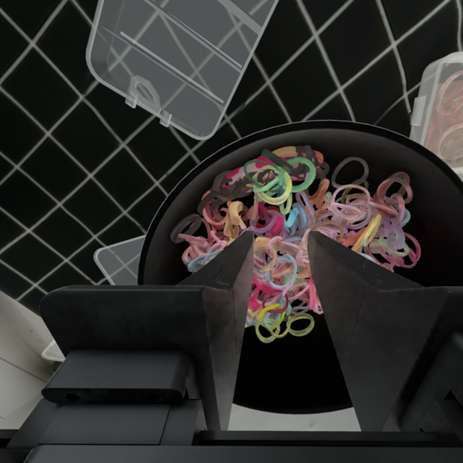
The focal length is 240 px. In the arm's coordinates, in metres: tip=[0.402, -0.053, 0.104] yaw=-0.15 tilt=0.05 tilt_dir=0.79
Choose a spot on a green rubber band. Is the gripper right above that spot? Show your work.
Green rubber band: at (305, 183)
Spot straight below the gripper: (270, 199)
Offset right in the picture ≈ 0.015 m
Offset up in the picture ≈ 0.020 m
Picture right, in the arm's axes = (cos(yaw), sin(yaw)) = (cos(-0.15), sin(-0.15)) = (0.989, -0.149)
Picture up, in the arm's axes = (-sin(yaw), cos(yaw)) = (0.149, 0.989)
Move = offset right * picture right + offset up * picture up = 0.015 * (0.989, -0.149) + 0.020 * (0.149, 0.989) = (0.018, 0.018) m
Goal = tip + move = (0.402, -0.053) + (0.018, 0.018) = (0.420, -0.035) m
Length of the move = sqrt(0.018^2 + 0.018^2) = 0.025 m
Lined up (within 0.02 m)? 0.025 >= 0.02, so no
